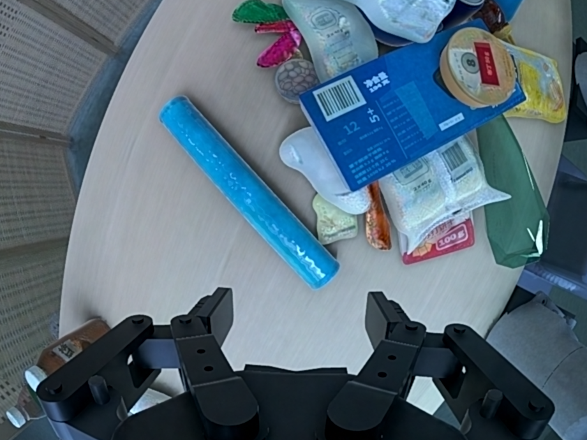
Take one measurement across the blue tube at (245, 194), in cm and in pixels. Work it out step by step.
Physical size ≈ 4.3 cm
Endpoints: (234, 205), (261, 180)
Size in pixels = √((261 - 234)² + (205 - 180)²) = 37 px
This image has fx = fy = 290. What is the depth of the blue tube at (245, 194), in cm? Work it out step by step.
Distance from the camera = focal length × physical size / size in pixels = 290 × 4.3 / 37 = 33.7 cm
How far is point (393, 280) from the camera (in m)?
0.365
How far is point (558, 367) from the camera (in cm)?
20.6
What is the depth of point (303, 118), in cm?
36.1
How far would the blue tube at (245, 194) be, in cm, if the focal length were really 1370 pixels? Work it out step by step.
Distance from the camera = focal length × physical size / size in pixels = 1370 × 4.3 / 37 = 159.2 cm
